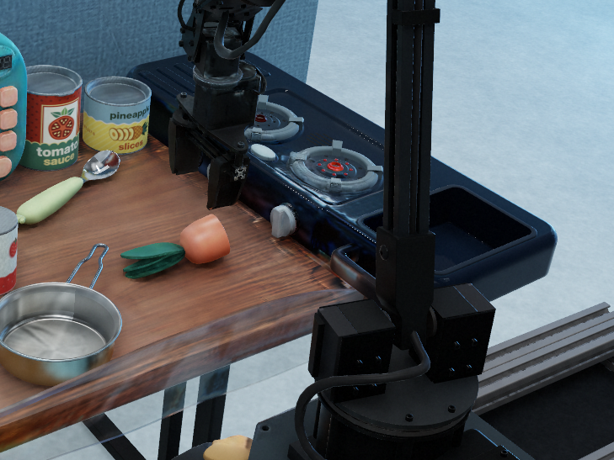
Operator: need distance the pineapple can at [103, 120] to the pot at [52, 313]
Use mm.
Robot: 281
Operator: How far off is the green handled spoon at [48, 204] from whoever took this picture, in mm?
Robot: 1031
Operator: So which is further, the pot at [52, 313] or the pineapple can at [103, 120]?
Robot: pineapple can
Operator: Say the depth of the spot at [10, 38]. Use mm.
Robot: 1135
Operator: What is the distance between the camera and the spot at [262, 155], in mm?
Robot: 1104
